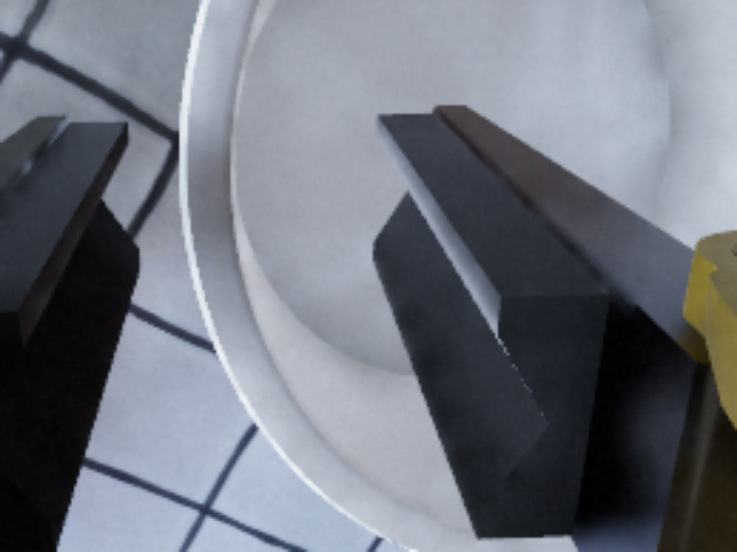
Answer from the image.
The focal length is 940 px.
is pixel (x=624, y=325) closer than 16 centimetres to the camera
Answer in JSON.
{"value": true}
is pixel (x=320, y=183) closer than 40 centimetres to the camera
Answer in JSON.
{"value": true}
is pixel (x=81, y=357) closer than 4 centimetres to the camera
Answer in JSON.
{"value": false}
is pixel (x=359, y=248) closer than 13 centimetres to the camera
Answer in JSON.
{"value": false}
